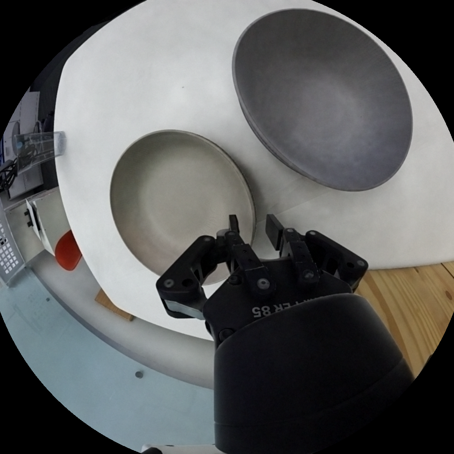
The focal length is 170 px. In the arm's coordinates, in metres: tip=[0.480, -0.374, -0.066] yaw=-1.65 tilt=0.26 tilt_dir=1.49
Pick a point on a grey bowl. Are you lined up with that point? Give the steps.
Grey bowl: at (296, 54)
Going straight down, the gripper lands at: (251, 219)
Gap right in the image ≈ 0.048 m
Gap up in the image ≈ 0.194 m
Image right, in the arm's axes = (cos(yaw), sin(yaw)) = (cos(-1.65), sin(-1.65)) = (-0.079, -0.997)
Image up, in the arm's axes = (-sin(yaw), cos(yaw)) = (0.997, -0.079)
Move = gap right · image right + gap up · image up = 0.048 · (-0.079, -0.997) + 0.194 · (0.997, -0.079) = (0.190, -0.063) m
Goal = tip + move = (0.480, -0.374) + (0.190, -0.063) = (0.670, -0.437) m
Length of the move = √(0.190² + (-0.063)²) = 0.200 m
Lined up (within 0.02 m)? 0.200 ≥ 0.02, so no
